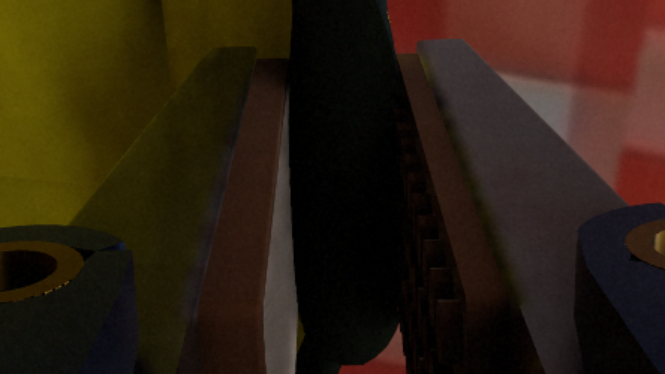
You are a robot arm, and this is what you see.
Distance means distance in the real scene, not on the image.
Give me the direct distance from the spot at pixel (117, 96) to the spot at pixel (29, 349). No need to be exact. Say it as you would aloud.
fifteen centimetres
Give me the direct distance from the spot at pixel (512, 168) to the spot at pixel (220, 335). No need to be exact. Say it as you would aloud.
two centimetres
Give me the direct distance from the spot at pixel (563, 296) to the spot at pixel (186, 54). No need to be exact. Say it as you would aloud.
ten centimetres
Report the depth value at the spot at pixel (117, 96). No need to be exact. Say it as you would aloud.
eighteen centimetres
